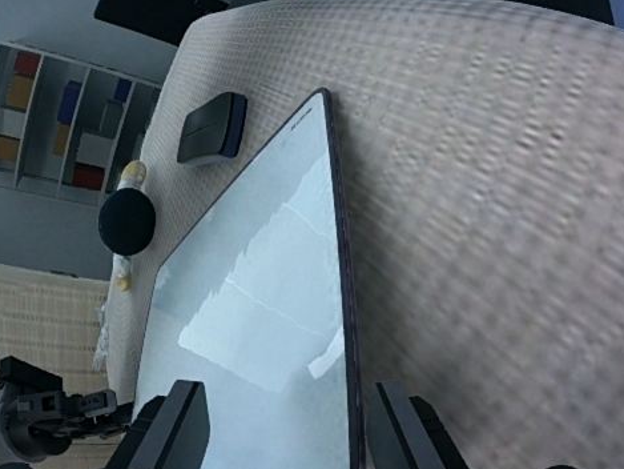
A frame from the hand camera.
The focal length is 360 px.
Euclidean distance the point at x=329, y=207 to the doll at x=116, y=228	339 millimetres
the point at x=60, y=311 to the black block at x=218, y=123 straight line	642 millimetres
the doll at x=116, y=228 depth estimate	385 millimetres
the black block at x=218, y=123 camera depth	270 millimetres
the point at x=312, y=377 z distance from camera	119 millimetres
farther one between the point at x=269, y=452 and the point at x=31, y=461	The point at x=31, y=461
